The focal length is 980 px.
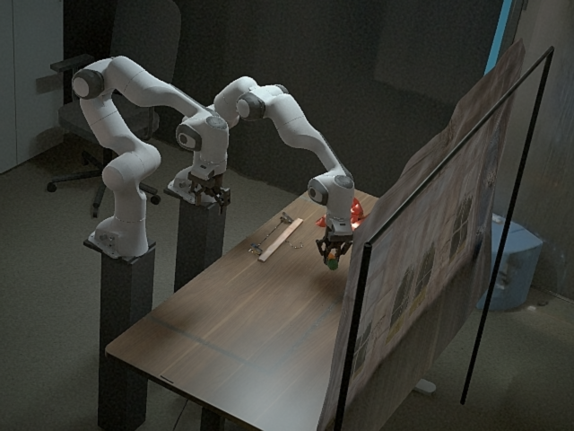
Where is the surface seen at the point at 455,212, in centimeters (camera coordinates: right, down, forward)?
(59.7, -1.1, 347.8)

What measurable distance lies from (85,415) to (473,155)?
1918 mm

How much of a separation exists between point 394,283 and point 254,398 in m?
0.555

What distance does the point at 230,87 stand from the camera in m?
3.615

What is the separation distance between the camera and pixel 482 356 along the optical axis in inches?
185.64

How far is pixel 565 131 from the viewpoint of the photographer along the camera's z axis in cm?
484.3

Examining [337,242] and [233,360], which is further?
[337,242]

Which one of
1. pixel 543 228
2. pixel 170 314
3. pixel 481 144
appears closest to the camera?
pixel 170 314

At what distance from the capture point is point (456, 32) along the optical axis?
192.56 inches

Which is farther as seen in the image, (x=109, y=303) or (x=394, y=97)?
(x=394, y=97)

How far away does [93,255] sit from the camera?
5.060 meters

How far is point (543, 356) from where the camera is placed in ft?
15.677

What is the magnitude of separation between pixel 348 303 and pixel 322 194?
33.05 inches

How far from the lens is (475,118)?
3263 millimetres

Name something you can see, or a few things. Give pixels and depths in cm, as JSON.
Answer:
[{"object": "wooden hanger", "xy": [282, 236], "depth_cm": 377.5}]

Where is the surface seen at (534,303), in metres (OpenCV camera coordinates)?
(1.306, 0.460, 5.160)

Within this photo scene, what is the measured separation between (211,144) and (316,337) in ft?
2.411

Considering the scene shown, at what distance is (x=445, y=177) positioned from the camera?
3.135m
